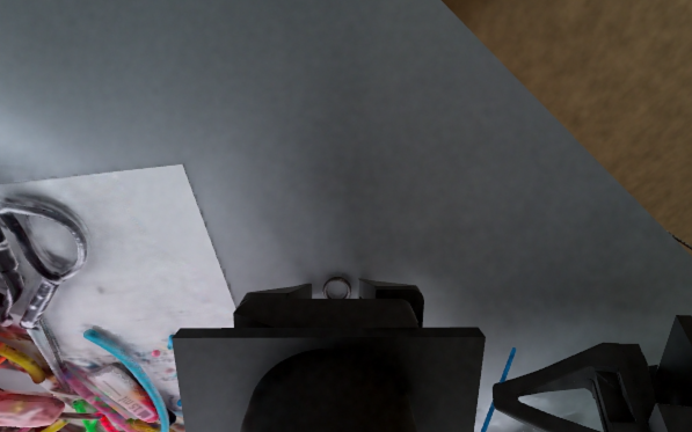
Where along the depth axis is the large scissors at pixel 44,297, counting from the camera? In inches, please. ~7 in
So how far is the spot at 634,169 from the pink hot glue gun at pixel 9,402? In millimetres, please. ~1494 mm
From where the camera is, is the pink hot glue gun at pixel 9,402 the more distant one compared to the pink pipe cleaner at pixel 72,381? No
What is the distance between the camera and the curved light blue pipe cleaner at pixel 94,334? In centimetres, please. ~21 cm
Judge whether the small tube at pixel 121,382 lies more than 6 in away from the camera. Yes
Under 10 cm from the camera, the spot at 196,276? No
